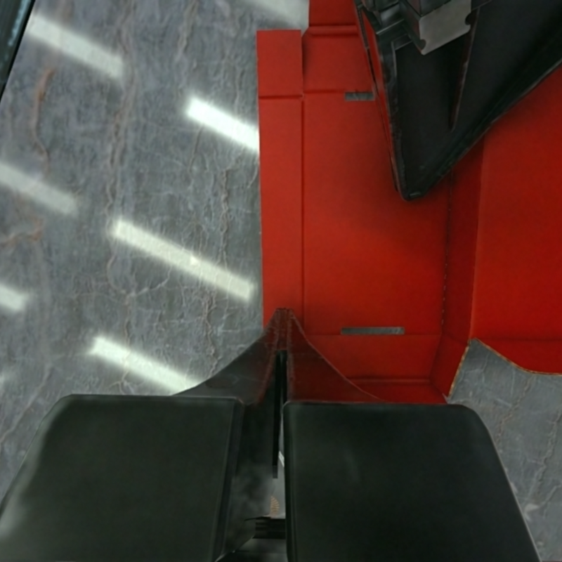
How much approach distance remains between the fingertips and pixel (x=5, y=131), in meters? 0.075
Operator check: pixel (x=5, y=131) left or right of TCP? left
